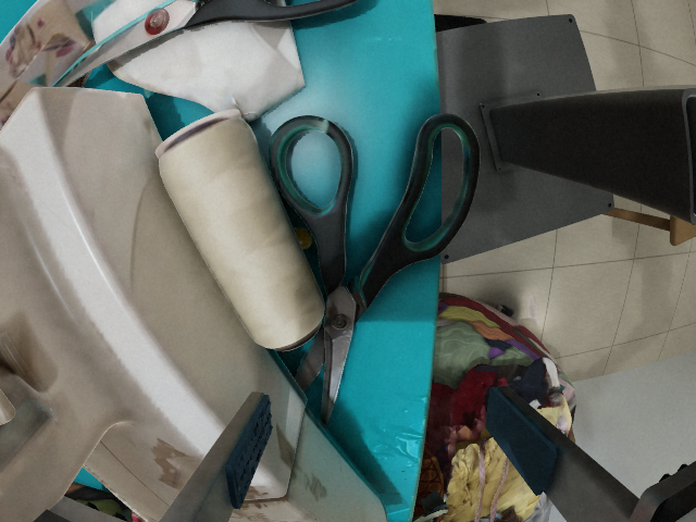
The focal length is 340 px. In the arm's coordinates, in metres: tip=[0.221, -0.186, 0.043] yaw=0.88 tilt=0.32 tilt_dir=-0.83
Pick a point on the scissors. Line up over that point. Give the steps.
Scissors: pixel (177, 13)
Spot straight below the gripper: (376, 309)
Gap right in the image ~ -0.108 m
Gap up in the image ~ 0.184 m
Image right, in the arm's axes = (cos(yaw), sin(yaw)) = (cos(0.88), sin(0.88)) = (0.637, 0.771)
Image up, in the arm's axes = (-sin(yaw), cos(yaw)) = (-0.771, 0.637)
Move = gap right * image right + gap up * image up = -0.108 * (0.637, 0.771) + 0.184 * (-0.771, 0.637) = (-0.211, 0.034) m
Target = tip + move = (0.221, -0.186) + (-0.211, 0.034) = (0.010, -0.152) m
Distance to move = sqrt((-0.211)**2 + 0.034**2) = 0.214 m
Already lined up (within 0.02 m)? 0.214 >= 0.02, so no
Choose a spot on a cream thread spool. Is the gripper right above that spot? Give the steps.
Cream thread spool: pixel (222, 219)
Spot straight below the gripper: (376, 309)
Gap right in the image ~ -0.076 m
Gap up in the image ~ 0.071 m
Image right, in the arm's axes = (cos(yaw), sin(yaw)) = (cos(0.88), sin(0.88)) = (0.637, 0.771)
Image up, in the arm's axes = (-sin(yaw), cos(yaw)) = (-0.771, 0.637)
Move = gap right * image right + gap up * image up = -0.076 * (0.637, 0.771) + 0.071 * (-0.771, 0.637) = (-0.103, -0.013) m
Target = tip + move = (0.221, -0.186) + (-0.103, -0.013) = (0.118, -0.199) m
Distance to move = sqrt((-0.103)**2 + (-0.013)**2) = 0.104 m
Lined up (within 0.02 m)? 0.104 >= 0.02, so no
